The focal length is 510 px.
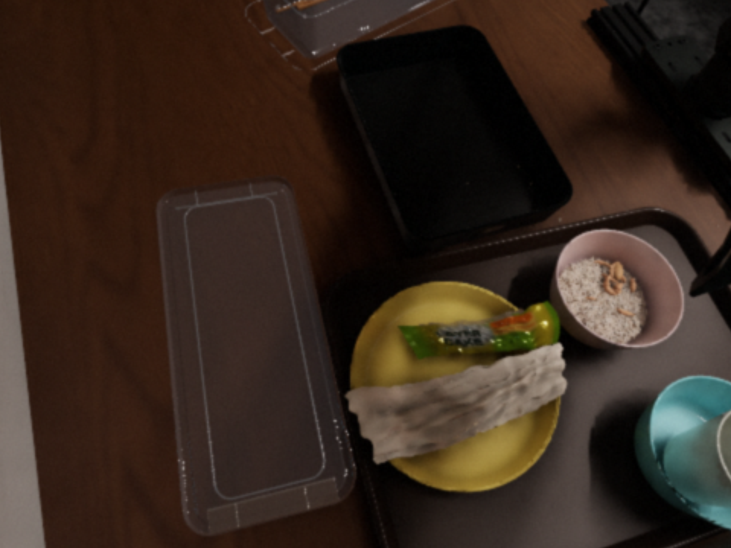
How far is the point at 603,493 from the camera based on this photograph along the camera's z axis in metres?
0.43

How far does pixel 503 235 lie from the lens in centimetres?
54.2

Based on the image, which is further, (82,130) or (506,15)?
(506,15)

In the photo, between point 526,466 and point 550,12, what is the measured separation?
607 mm

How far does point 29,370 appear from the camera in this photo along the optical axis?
0.44m

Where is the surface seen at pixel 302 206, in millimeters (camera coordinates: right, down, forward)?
(-67, -72, 538)

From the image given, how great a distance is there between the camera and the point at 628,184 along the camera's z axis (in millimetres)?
585

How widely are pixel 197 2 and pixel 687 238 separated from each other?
25.75 inches

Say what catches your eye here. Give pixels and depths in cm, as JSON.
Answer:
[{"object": "green snack wrapper", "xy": [521, 324], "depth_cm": 45.9}, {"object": "white napkin", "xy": [424, 411], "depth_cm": 42.1}, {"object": "pale pink bowl", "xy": [663, 312], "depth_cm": 48.0}, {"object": "black bin", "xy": [428, 122], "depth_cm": 59.8}, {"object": "clear plastic lid", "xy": [238, 410], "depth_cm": 44.0}]

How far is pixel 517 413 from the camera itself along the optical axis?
42.9cm

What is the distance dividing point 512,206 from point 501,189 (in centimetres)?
2.3

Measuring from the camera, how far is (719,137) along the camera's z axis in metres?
0.57

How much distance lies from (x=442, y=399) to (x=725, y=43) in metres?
0.46

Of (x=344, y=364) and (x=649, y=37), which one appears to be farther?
(x=649, y=37)

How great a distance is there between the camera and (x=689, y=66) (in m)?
0.61

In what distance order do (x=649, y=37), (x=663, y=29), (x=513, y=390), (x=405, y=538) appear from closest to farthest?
(x=405, y=538)
(x=513, y=390)
(x=649, y=37)
(x=663, y=29)

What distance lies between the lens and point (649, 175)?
0.59 m

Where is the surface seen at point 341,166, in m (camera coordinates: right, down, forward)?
(-0.026, -0.119, 0.565)
